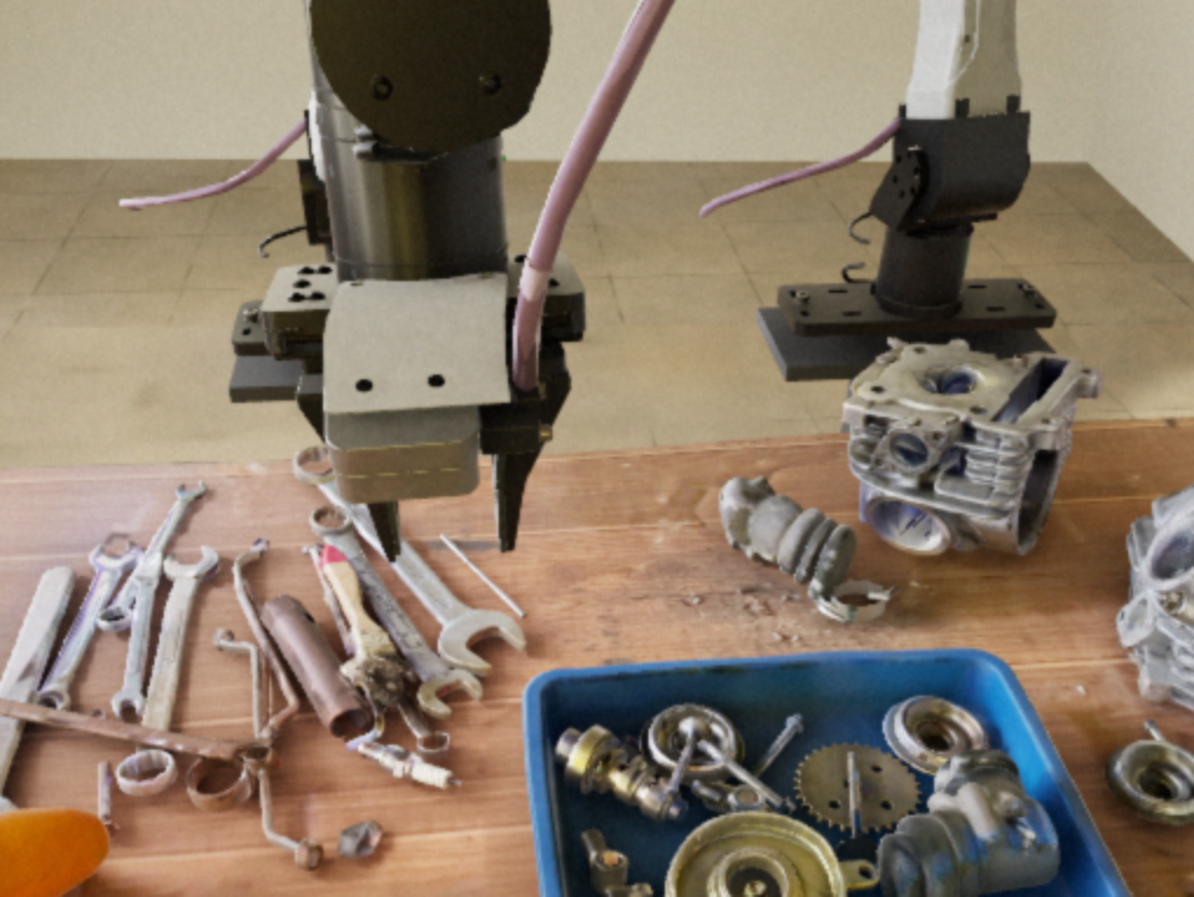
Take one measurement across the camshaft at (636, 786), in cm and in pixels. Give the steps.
True size: about 6.6 cm
Endpoints: (559, 740), (683, 814)
Apparent size = sqrt((683 - 559)^2 + (814 - 740)^2) = 144 px
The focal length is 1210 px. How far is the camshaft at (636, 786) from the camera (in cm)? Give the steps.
Distance from the camera = focal length * true size / apparent size = 1210 * 6.6 / 144 = 55.5 cm
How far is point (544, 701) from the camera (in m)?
0.573
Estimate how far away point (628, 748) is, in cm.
57.8
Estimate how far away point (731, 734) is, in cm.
57.5
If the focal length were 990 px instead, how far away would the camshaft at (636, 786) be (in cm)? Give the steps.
Distance from the camera = focal length * true size / apparent size = 990 * 6.6 / 144 = 45.4 cm
